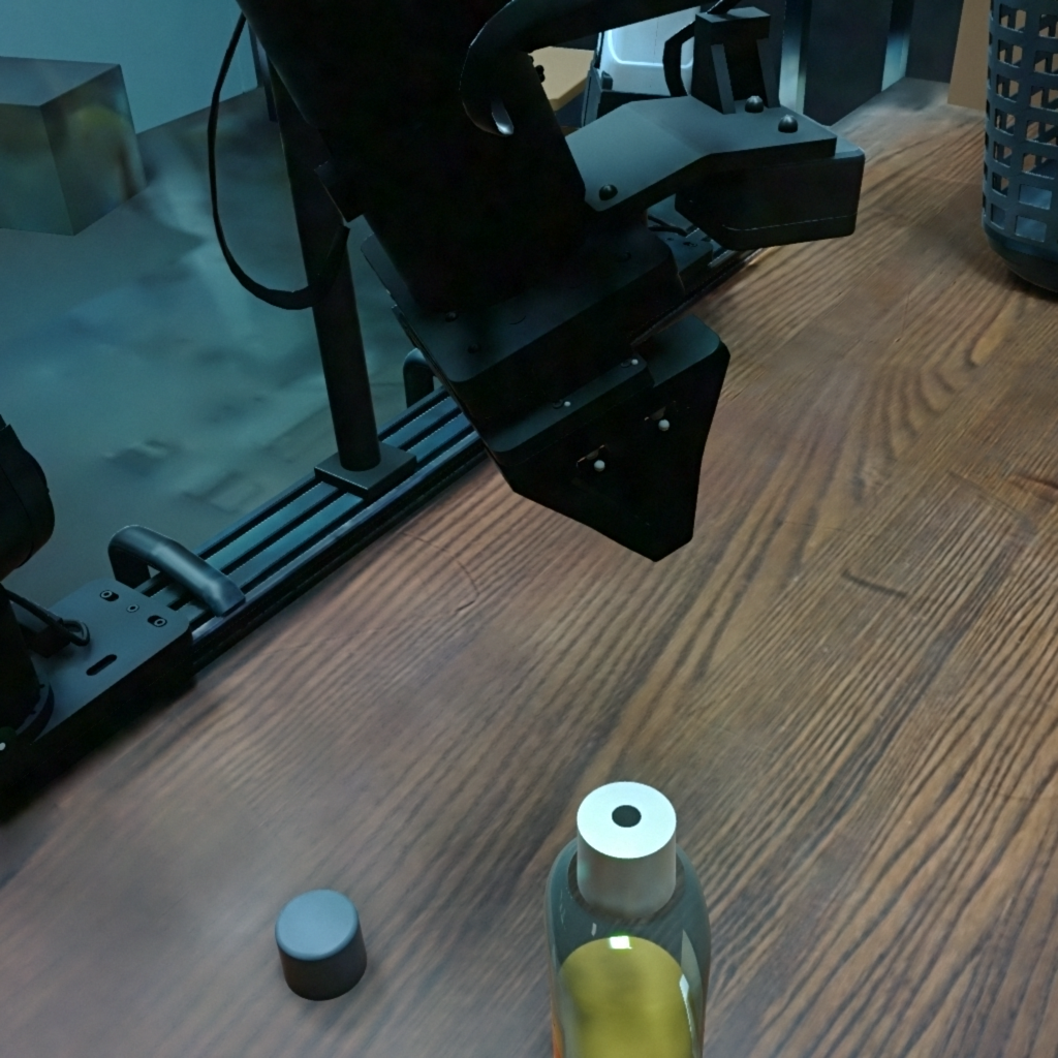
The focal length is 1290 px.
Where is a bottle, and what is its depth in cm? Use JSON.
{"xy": [614, 915], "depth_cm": 34.6}
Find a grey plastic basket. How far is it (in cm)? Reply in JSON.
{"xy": [1013, 211], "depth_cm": 89.1}
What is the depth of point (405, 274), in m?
0.346
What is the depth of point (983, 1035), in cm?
46.1
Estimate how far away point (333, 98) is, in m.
0.304
